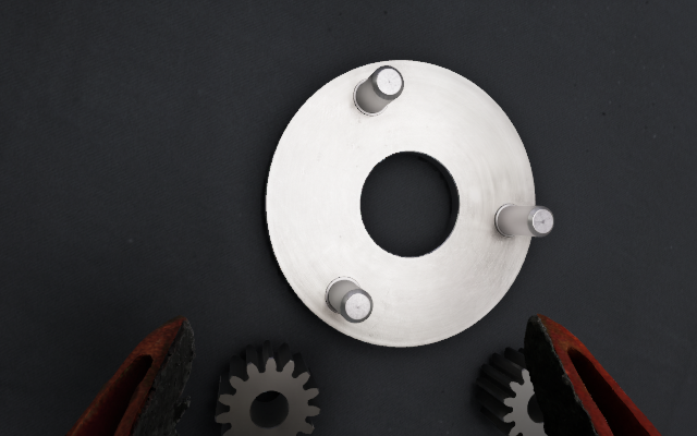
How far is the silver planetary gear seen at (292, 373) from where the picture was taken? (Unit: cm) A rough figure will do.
Close to 18cm.
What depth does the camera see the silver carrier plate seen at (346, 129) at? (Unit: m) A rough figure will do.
Maybe 0.20m.
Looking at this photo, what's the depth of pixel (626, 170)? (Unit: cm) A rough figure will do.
It's about 25cm away.
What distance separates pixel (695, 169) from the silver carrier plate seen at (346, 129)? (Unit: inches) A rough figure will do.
~9in
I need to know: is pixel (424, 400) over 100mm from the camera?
Yes
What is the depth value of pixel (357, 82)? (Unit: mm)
It's roughly 201mm from the lens.
